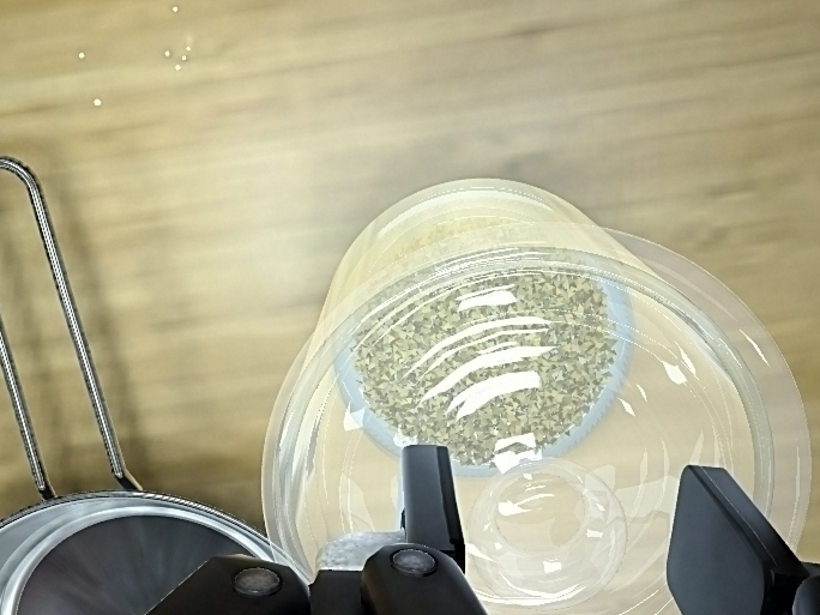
**Which side of the fingers is the silver pan at (59, 588) on, and how far over in inches? Format: JSON Count right as positive.**
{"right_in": -4.8}

**Guess how far the silver pan at (59, 588) is from the lens. In inches, please. Format: JSON**
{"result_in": 11.6}

**how far should the hand go to the side and up or down to be in front of the point at (85, 217)
In inches, please. Format: JSON Use signs: + is right and up.**
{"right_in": -4.2, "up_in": 1.1}

**Distance of the point at (300, 42) from the gripper fingertips in inches? Format: JSON**
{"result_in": 5.4}

**What about the point at (34, 446), within 10 inches of the jaw tips? Format: JSON**
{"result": true}

**Along the approach vector, what's the offset from the TCP to the point at (85, 217) in inches? Format: JSON**
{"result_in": 4.2}

